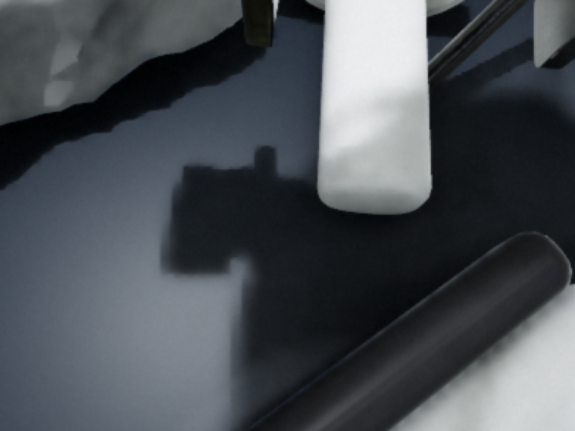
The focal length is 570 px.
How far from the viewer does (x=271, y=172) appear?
23.2 centimetres

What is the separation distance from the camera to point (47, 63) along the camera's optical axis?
191mm

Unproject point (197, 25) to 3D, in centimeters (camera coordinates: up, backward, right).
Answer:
(7.2, -21.4, -3.4)

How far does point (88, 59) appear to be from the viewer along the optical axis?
0.197 m

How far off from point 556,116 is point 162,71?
6.90 inches

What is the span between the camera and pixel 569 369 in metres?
0.168

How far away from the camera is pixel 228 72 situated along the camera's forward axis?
0.245 meters

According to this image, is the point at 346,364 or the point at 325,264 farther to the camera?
the point at 325,264

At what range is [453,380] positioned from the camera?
6.96 inches

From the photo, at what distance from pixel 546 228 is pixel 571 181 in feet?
0.086

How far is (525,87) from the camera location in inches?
10.17

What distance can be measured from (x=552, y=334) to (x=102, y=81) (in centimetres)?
17.7

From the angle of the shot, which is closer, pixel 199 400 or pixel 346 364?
pixel 346 364

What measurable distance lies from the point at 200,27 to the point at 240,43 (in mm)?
38

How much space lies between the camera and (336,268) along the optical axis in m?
0.222

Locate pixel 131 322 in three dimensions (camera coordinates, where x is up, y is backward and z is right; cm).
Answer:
(-3.9, -20.8, -5.7)
